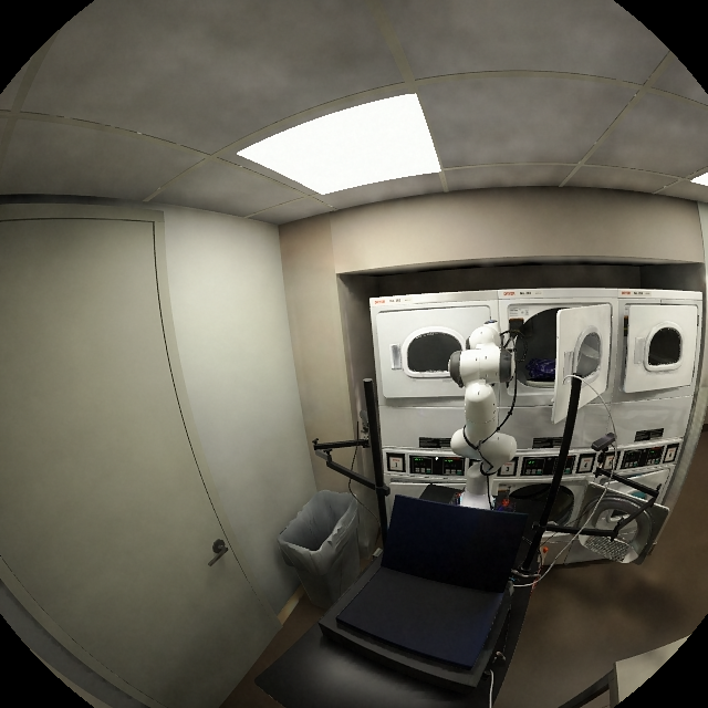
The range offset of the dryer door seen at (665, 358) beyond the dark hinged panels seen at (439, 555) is 299 millimetres.
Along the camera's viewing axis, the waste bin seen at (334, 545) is 1488 millimetres out.
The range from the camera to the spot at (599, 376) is 1157 millimetres.
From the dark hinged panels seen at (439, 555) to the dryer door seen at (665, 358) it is 1582 millimetres.
